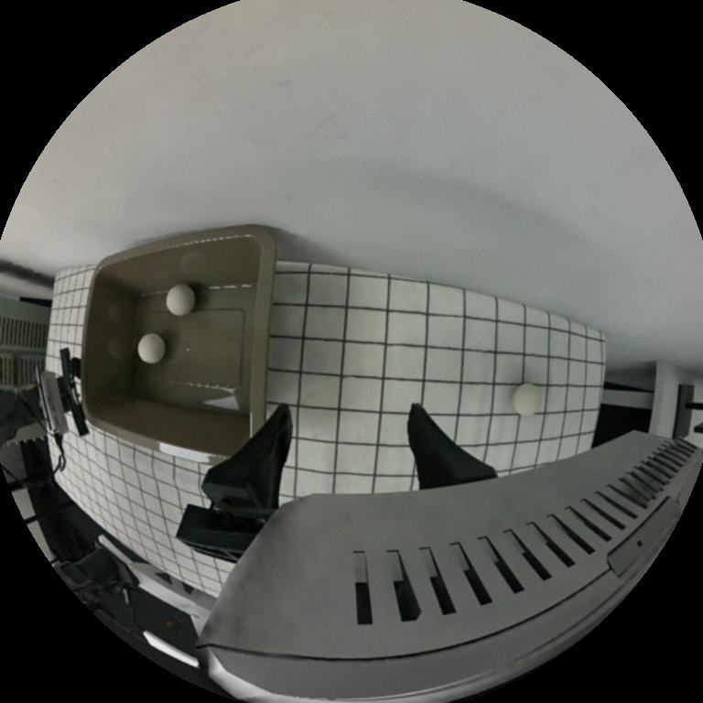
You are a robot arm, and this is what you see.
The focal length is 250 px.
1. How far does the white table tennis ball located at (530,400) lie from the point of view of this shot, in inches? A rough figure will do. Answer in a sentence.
The range from the camera to the white table tennis ball located at (530,400) is 10 inches.
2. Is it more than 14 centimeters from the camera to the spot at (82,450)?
Yes
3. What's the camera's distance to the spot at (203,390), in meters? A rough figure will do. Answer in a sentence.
In camera coordinates, the spot at (203,390) has a depth of 0.29 meters.
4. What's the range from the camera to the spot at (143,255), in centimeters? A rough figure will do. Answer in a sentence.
The spot at (143,255) appears at a camera distance of 21 centimeters.
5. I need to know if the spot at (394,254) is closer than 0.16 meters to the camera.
No
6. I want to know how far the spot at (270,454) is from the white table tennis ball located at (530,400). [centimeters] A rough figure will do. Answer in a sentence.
The white table tennis ball located at (530,400) lies at a distance from the spot at (270,454) of about 28 centimeters.
